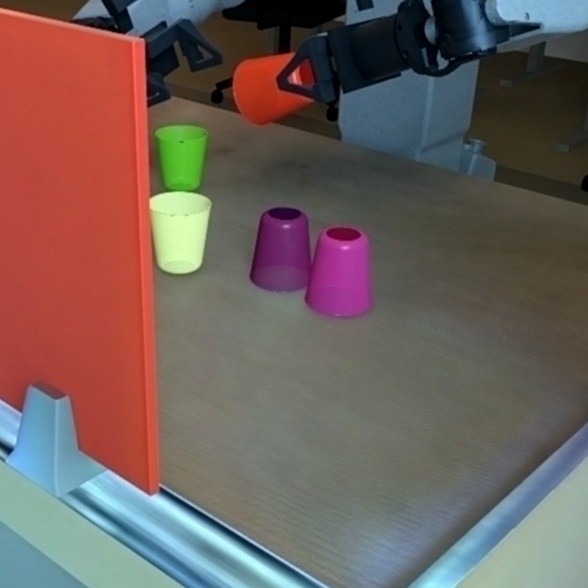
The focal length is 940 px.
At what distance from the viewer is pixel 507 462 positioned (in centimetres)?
83.5

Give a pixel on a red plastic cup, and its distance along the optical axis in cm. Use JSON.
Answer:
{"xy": [263, 103], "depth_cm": 106.0}

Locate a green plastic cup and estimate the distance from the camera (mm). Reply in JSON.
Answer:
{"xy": [189, 152], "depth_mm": 1360}

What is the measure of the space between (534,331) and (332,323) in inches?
8.70

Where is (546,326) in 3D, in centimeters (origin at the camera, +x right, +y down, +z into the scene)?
(27.8, 3.7, 107.0)

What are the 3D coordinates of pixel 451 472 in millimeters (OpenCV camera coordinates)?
(135, 154, 815)

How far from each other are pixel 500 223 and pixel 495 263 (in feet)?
0.464

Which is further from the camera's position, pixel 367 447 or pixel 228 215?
pixel 228 215

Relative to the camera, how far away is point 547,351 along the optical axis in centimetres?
101.9

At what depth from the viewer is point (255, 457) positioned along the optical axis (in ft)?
2.677

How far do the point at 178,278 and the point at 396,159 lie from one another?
583 mm

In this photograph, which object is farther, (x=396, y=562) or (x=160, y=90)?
(x=160, y=90)

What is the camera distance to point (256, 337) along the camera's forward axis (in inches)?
39.79

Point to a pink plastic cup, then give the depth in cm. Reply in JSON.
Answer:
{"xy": [344, 249], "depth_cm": 103.8}

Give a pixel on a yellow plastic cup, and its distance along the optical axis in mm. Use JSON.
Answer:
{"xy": [170, 225], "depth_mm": 1099}

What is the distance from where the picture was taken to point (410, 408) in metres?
0.903

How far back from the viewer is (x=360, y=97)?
165.6 cm

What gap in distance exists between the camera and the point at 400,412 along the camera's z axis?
896mm

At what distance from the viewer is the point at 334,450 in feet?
2.734

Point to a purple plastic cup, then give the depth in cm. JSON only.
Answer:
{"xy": [277, 250], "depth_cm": 109.4}

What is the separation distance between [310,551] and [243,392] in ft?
0.752

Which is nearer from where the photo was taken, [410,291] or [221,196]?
[410,291]
